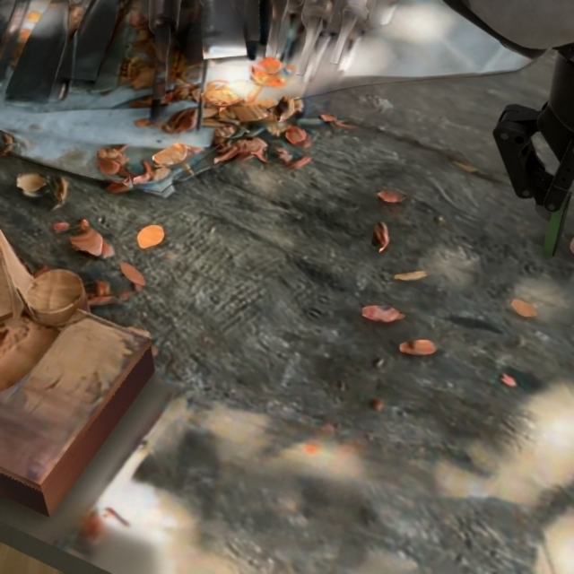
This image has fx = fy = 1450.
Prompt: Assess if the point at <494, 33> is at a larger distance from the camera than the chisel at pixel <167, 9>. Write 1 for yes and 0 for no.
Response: 0

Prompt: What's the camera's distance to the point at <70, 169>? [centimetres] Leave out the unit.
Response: 105.1

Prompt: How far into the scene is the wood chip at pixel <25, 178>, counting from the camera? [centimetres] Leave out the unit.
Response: 104.2

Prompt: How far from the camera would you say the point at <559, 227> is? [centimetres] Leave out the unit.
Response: 96.0

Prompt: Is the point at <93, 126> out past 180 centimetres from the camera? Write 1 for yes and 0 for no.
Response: 0

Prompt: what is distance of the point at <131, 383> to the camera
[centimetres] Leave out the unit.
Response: 89.9

